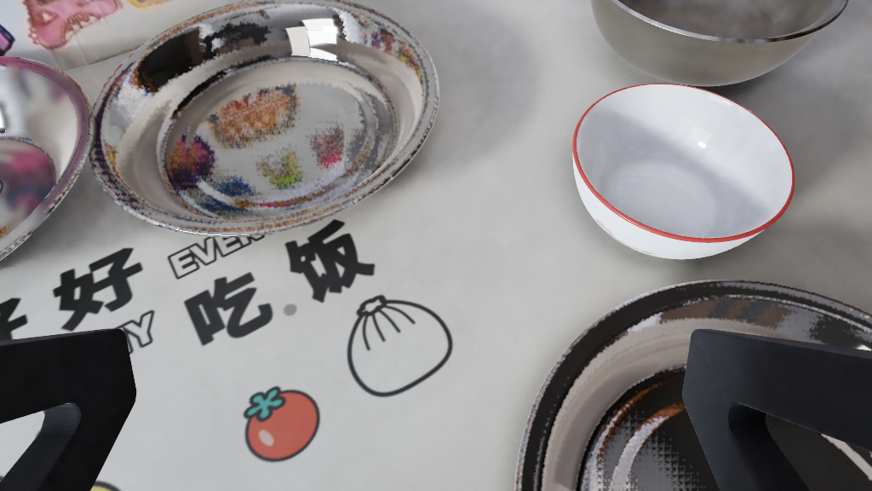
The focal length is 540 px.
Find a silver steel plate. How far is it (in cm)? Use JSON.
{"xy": [318, 101], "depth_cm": 28.6}
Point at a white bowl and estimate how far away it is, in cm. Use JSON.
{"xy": [640, 172], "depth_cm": 25.1}
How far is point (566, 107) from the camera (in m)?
0.28
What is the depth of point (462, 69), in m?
0.30
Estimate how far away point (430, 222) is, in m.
0.24
